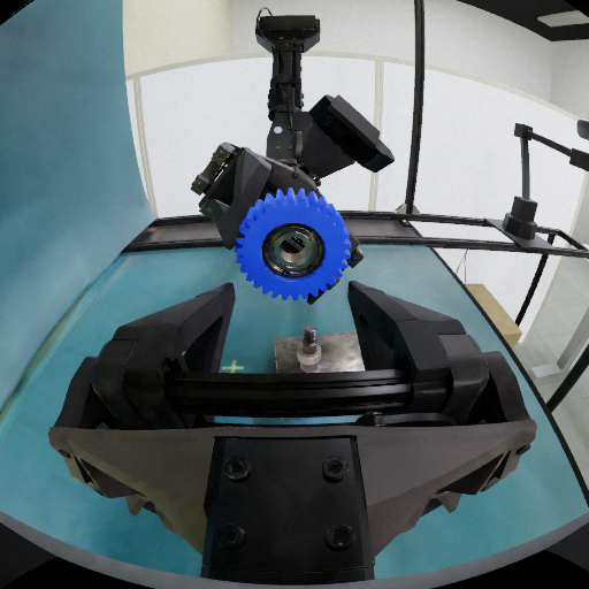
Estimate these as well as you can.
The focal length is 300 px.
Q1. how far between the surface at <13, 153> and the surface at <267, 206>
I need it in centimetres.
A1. Around 48.2 centimetres.

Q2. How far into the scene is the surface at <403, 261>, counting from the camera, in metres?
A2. Depth: 0.572 metres.

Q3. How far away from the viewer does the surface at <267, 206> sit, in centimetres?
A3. Looks like 14.5 centimetres.

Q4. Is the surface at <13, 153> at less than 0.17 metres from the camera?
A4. No

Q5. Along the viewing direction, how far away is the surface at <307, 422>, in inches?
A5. About 11.3 inches.

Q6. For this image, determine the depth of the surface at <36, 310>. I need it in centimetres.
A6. Somewhere near 36.2 centimetres.

